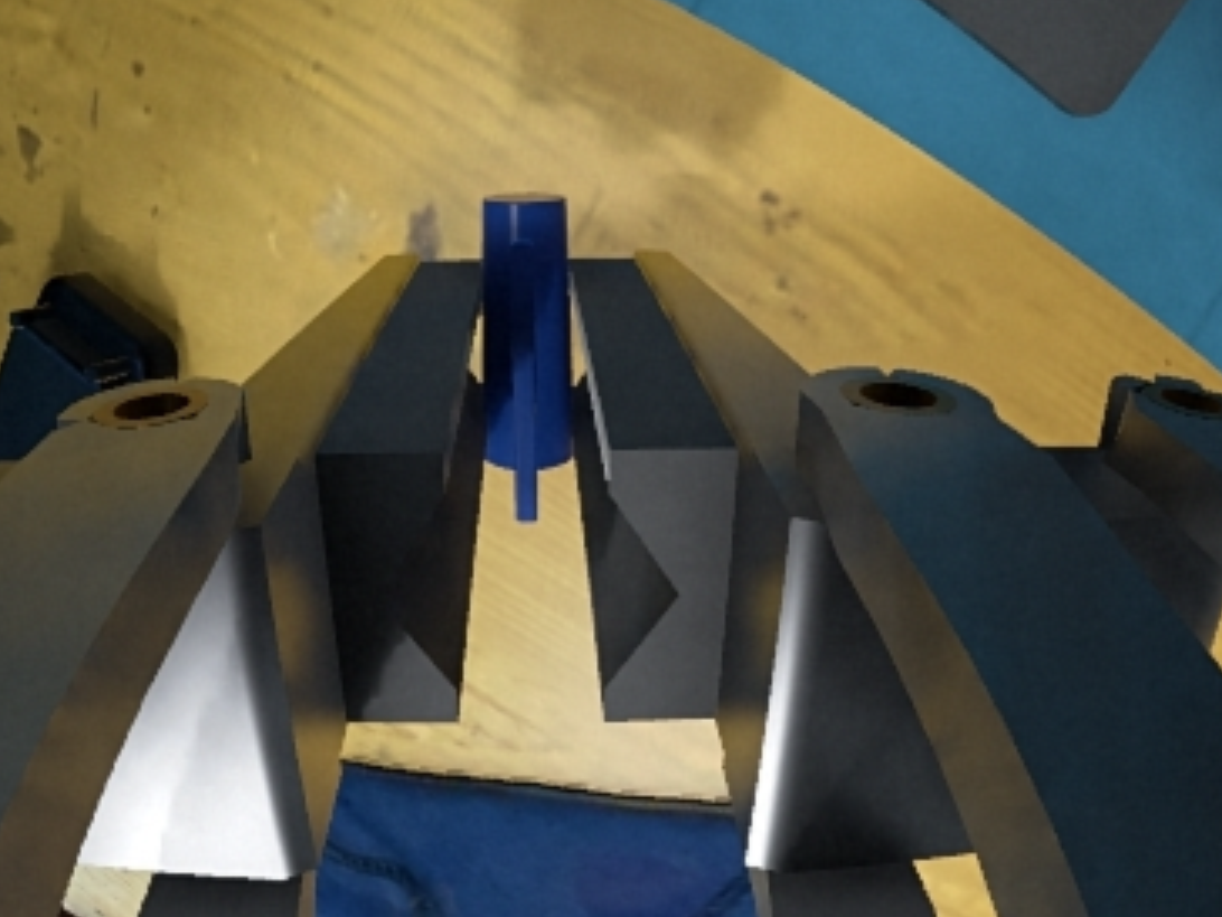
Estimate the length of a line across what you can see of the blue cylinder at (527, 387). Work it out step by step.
True span ≈ 3.7 cm
Edge pixels: (527, 191), (527, 524)
Apparent span = 524 - 191 = 333 px
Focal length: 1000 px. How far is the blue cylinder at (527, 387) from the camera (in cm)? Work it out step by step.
Distance from the camera = focal length · true span / apparent span = 1000 · 3.7 / 333 = 11.1 cm
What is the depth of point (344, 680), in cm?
6.4
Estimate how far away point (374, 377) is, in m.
0.07
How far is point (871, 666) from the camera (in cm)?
4.7
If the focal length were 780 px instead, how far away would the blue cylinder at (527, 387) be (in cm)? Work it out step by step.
Distance from the camera = focal length · true span / apparent span = 780 · 3.7 / 333 = 8.7 cm
